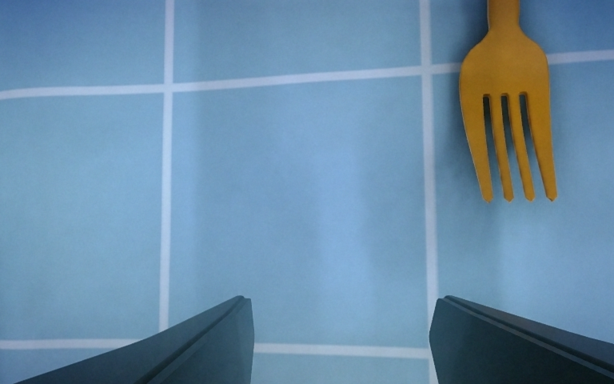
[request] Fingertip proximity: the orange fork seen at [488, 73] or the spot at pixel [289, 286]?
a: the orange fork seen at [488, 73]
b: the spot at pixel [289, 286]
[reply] b
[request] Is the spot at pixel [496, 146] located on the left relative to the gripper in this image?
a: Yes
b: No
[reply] b
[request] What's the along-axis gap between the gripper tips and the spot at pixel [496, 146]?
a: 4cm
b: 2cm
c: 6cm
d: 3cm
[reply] c
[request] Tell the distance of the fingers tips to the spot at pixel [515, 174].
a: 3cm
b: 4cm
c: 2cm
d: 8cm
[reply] d
